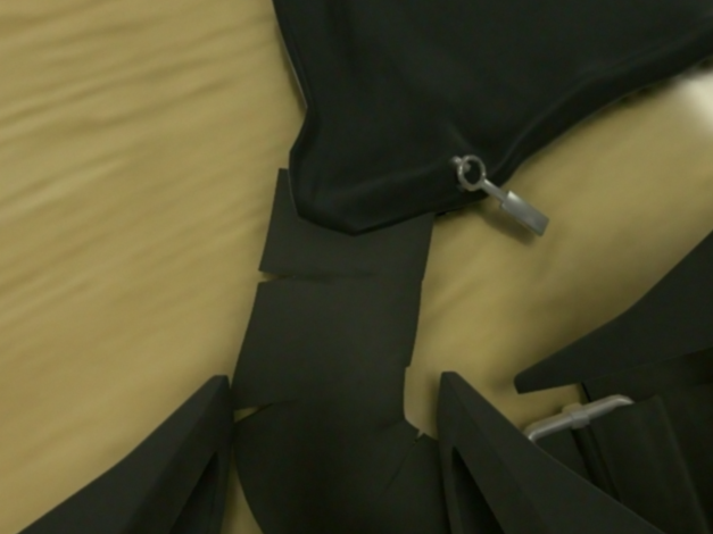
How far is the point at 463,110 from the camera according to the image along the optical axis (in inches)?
5.09

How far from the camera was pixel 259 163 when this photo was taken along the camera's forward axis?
0.437 feet

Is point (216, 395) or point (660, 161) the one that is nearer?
point (216, 395)

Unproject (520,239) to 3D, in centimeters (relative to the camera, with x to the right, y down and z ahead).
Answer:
(4.1, -0.7, 13.1)

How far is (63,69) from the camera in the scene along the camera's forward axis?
0.452ft

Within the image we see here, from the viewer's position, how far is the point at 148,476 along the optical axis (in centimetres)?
6.8

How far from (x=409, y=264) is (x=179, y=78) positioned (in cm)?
7.9

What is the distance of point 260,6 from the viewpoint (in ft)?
0.477

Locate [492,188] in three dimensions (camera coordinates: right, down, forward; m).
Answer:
(0.031, -0.018, 0.119)

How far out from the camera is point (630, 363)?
0.253 ft

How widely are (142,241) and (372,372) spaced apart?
6.4cm

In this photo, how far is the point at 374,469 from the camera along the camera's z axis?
0.110 metres

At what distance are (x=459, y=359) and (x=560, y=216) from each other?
0.045 meters

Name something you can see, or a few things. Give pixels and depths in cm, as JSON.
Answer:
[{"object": "silver sliding buckle", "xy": [586, 437], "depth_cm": 10.9}]

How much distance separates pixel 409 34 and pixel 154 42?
2.71 inches

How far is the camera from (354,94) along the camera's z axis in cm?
12.6

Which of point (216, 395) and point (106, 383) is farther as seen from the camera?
point (106, 383)
